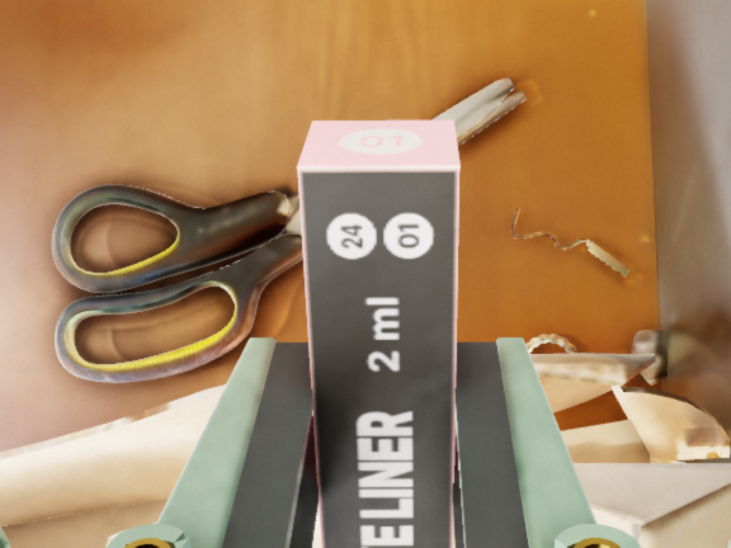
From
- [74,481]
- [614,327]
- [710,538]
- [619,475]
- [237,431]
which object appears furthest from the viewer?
[614,327]

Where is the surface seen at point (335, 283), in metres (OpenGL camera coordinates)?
(-0.004, -0.001, -0.133)

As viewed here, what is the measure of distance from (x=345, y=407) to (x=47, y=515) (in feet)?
0.829

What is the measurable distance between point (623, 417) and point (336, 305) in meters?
0.247

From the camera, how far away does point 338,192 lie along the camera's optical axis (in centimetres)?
12.7

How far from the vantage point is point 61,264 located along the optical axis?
1.192 feet

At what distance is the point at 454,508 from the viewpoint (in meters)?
0.143

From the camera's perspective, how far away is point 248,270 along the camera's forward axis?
1.178ft

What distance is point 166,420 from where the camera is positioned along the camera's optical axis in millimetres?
274

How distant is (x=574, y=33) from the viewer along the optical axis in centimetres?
37.7

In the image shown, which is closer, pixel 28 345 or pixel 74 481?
pixel 74 481

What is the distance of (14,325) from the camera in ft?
1.216

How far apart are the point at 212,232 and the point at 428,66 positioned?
11.1cm

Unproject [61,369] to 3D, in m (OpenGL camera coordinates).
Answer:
(-0.118, -0.037, -0.367)

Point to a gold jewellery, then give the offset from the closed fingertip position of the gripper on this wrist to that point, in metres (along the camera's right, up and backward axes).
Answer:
[617,264], offset (0.096, 0.025, -0.203)

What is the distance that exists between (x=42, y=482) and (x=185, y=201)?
120 mm

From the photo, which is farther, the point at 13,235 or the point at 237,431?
the point at 13,235

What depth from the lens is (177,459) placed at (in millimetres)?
330
